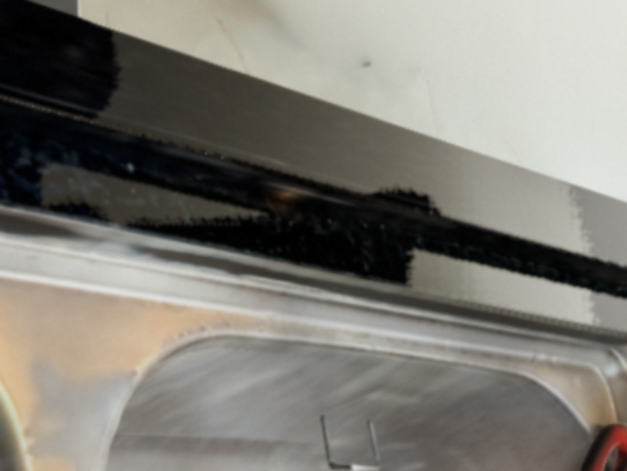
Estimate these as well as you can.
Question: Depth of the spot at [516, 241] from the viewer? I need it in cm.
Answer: 52.2 centimeters

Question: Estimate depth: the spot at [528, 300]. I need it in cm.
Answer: 53.5 centimeters

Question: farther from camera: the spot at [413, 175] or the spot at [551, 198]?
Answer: The spot at [551, 198]

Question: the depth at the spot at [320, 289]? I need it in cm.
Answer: 45.7 centimeters

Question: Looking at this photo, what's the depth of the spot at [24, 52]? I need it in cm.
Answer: 35.0 centimeters

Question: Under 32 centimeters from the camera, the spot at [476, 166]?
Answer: No

